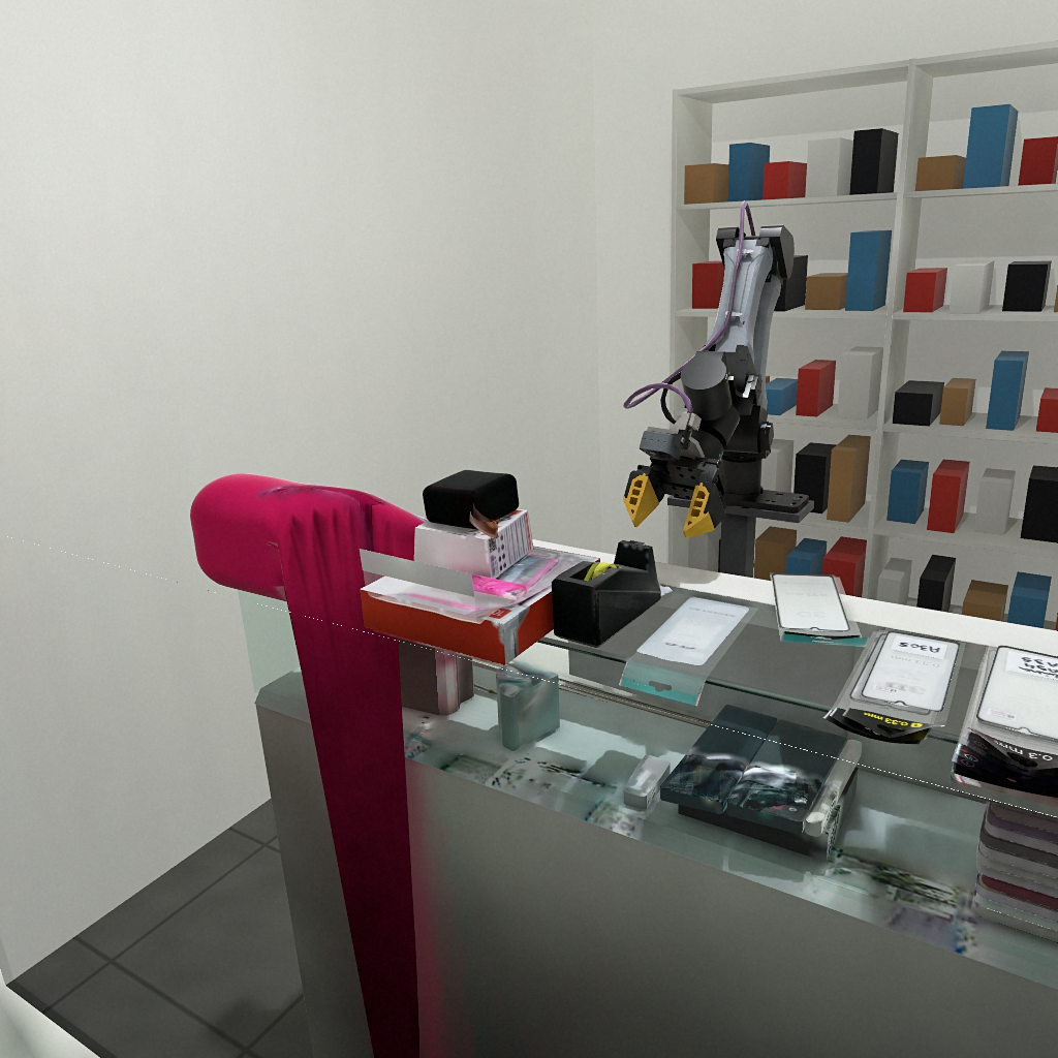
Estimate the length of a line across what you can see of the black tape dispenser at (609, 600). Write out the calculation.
Real span: about 8.5 cm
Opposite edges: (586, 561), (624, 626)
Span in the image = sqrt((624 - 586)^2 + (626 - 561)^2) = 75 px
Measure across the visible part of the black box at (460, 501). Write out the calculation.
Real span: about 11.2 cm
Opposite edges: (422, 498), (517, 507)
Span in the image = sqrt((517 - 422)^2 + (507 - 498)^2) = 95 px
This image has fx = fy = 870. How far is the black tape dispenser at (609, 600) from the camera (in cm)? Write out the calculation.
Distance = focal length * real span / span in the image = 870 * 8.5 / 75 = 98.6 cm
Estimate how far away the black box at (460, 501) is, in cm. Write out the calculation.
Distance = focal length * real span / span in the image = 870 * 11.2 / 95 = 102.6 cm
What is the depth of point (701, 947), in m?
0.98
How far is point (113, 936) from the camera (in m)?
2.04
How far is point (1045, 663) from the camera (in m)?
0.82
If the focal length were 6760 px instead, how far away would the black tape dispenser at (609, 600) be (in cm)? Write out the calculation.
Distance = focal length * real span / span in the image = 6760 * 8.5 / 75 = 766.1 cm
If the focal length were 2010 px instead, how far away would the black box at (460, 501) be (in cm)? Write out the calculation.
Distance = focal length * real span / span in the image = 2010 * 11.2 / 95 = 237.0 cm
